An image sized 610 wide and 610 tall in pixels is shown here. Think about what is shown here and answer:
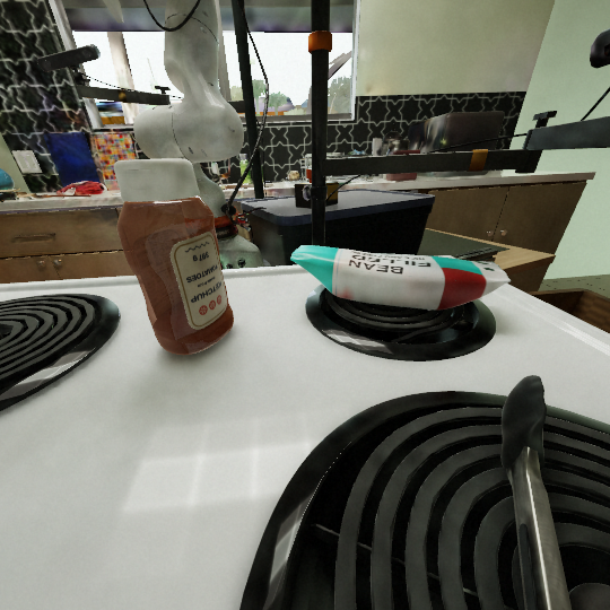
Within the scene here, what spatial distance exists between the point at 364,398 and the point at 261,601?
0.117m

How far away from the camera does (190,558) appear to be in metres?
0.103

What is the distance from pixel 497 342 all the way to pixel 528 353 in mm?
21

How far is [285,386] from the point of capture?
0.635 ft

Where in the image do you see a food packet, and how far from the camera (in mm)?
(378,272), 255 mm

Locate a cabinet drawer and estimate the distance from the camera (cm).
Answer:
[15, 236], 125.9 cm

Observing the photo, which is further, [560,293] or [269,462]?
[560,293]

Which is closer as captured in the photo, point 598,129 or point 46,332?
point 46,332

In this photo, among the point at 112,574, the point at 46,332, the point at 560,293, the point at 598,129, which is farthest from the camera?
the point at 560,293

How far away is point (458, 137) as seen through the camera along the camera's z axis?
1.478 m

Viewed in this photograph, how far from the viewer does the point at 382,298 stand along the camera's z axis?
26.1cm

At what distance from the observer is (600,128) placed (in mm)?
316

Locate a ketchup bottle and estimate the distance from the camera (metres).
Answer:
(177,247), 0.199 metres

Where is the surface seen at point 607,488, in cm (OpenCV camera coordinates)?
(13.4, 8.3, 11.5)

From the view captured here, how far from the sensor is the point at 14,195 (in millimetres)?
1284

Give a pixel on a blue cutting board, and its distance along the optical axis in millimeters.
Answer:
(78, 164), 1716 millimeters

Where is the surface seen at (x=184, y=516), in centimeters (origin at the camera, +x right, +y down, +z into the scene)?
(-5.7, 10.2, 11.7)

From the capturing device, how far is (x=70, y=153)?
169.4 cm

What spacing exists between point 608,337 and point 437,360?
14.6cm

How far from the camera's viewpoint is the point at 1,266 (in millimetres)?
1332

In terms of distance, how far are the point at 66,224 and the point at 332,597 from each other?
1.746 metres
